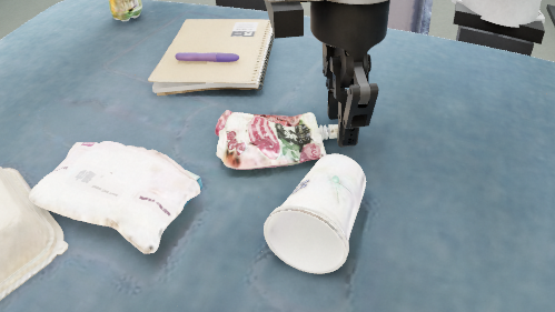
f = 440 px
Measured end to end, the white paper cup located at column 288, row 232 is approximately 4.3 inches.
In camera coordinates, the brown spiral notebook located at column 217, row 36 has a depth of 26.6 inches.
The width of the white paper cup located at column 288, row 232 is 2.4 inches.
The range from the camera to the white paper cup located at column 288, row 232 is 15.3 inches.
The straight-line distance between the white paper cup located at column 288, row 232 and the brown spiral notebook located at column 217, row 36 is 15.6 inches.
